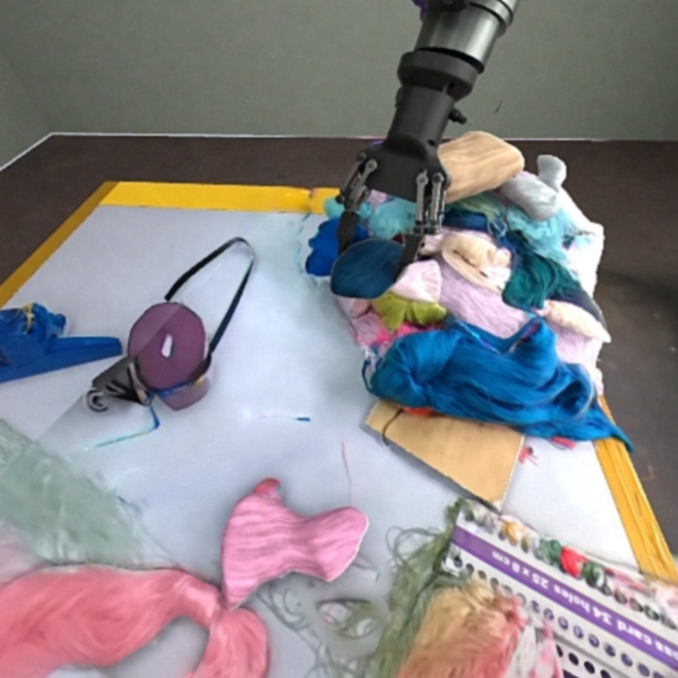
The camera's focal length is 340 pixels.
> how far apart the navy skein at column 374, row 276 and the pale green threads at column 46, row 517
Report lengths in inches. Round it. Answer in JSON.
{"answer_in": 22}
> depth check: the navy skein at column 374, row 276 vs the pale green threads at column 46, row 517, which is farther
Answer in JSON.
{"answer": "pale green threads"}
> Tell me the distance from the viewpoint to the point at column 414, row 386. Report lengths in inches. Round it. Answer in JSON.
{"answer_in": 20}
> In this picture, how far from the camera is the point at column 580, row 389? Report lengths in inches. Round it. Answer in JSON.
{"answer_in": 20}
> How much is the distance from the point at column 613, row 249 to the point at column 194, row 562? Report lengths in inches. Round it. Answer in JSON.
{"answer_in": 87}
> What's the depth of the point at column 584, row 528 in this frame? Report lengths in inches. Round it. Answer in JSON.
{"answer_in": 19}
